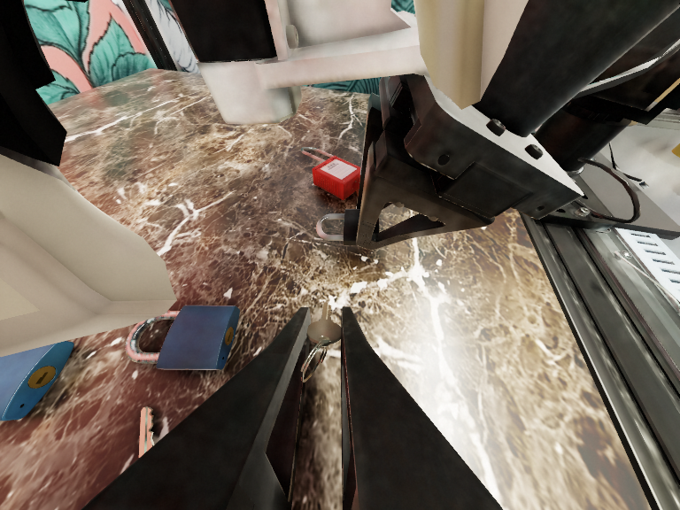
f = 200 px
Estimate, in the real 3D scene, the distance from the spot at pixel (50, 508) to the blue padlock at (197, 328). 3.5 inches
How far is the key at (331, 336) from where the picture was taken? 3.6 inches
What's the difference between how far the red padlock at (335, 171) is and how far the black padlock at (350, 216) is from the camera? 2.1 inches
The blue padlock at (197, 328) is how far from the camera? 4.8 inches
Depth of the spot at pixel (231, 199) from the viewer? 8.4 inches
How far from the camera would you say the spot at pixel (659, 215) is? 8.4 inches
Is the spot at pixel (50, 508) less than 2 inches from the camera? no
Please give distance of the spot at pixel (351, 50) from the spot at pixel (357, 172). 5.9 inches
